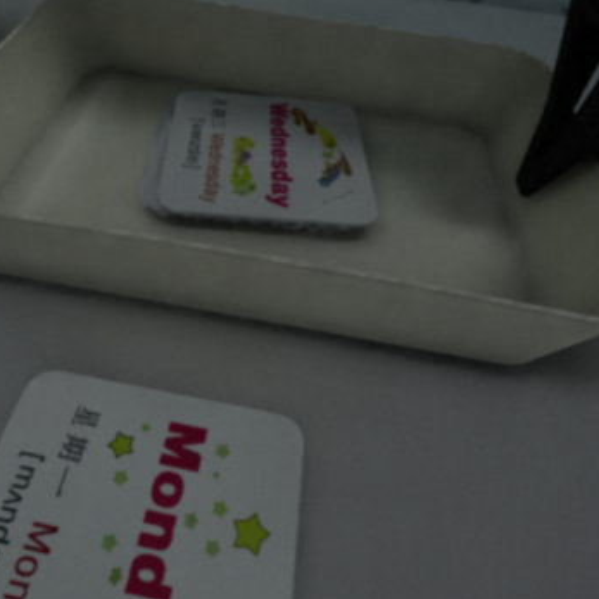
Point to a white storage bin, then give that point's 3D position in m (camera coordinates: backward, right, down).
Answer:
(435,159), at (-0.254, 0.070, -0.075)

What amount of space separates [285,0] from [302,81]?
0.16 meters

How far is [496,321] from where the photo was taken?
14.9cm

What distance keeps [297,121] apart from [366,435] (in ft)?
0.55

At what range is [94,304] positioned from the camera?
15.6 centimetres

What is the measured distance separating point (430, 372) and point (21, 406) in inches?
6.03

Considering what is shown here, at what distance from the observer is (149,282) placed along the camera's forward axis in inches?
5.80

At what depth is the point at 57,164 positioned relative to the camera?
0.19m

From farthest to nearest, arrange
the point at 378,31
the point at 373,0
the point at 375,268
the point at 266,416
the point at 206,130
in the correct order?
the point at 373,0 → the point at 378,31 → the point at 206,130 → the point at 375,268 → the point at 266,416

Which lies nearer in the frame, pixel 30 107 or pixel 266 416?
pixel 266 416

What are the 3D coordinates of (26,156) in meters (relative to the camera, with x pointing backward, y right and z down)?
(-0.193, -0.140, -0.072)

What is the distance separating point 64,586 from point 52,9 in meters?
0.27

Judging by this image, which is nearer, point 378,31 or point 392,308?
point 392,308

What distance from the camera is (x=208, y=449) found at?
5.15 inches

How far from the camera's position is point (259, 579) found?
11.3cm

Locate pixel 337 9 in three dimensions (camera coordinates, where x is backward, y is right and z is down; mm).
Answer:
(-377, 23, -238)

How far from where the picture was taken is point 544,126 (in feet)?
0.71

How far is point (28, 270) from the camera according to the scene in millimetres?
147
